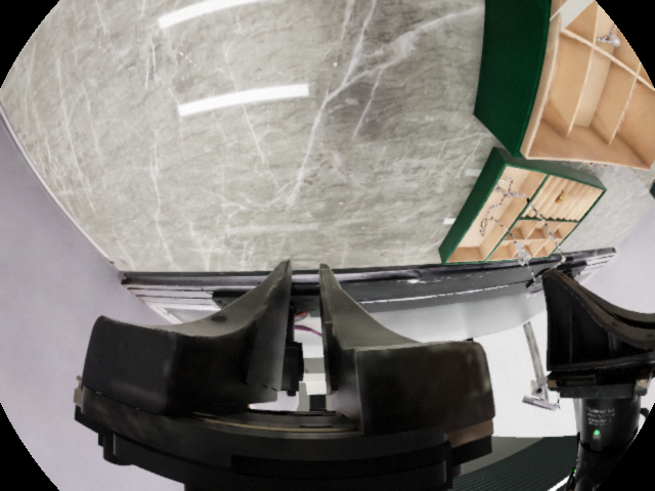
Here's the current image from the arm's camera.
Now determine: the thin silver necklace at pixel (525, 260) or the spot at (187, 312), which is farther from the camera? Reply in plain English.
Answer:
The spot at (187, 312).
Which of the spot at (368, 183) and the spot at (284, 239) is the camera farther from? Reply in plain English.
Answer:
The spot at (284, 239) is the more distant one.
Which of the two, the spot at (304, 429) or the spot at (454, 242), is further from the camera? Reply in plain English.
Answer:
Farther: the spot at (454, 242)
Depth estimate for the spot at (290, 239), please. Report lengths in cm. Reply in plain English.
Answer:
27.3cm, roughly.
